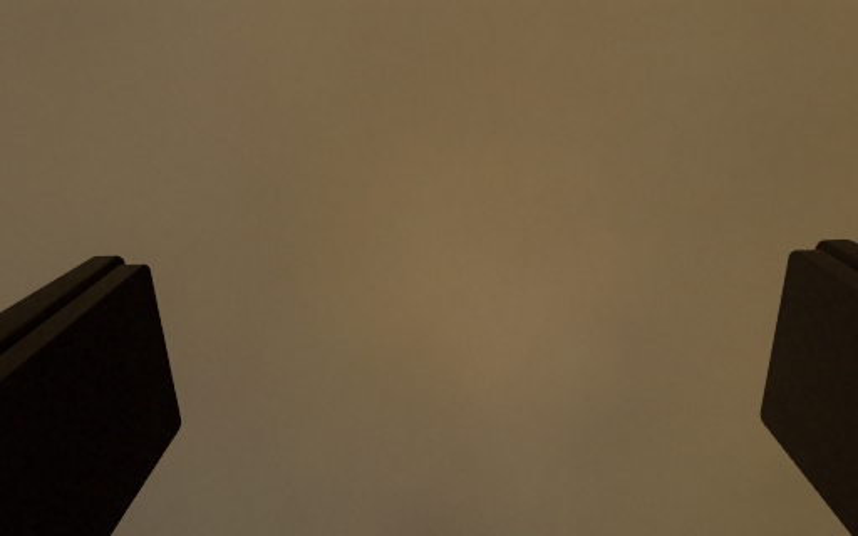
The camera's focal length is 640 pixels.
How big a vertical shift, in the gripper's frame, aims the gripper at the point at (203,104) in millimeters? Just the number. Positive means down.
-17
In the wrist camera image, what side-to-side and up-down translation aligns the tool tip with the point at (109,96) in millimeters? Just the number. Count right and down as positive.
[-81, -19]
State the distance between the gripper fingertips and the point at (749,151). (Unit: millimeters) Just the number.
188
Would the gripper still be short of the point at (109,96) after advancing 36 millimetres in the direction it points? Answer yes or no.
Yes.
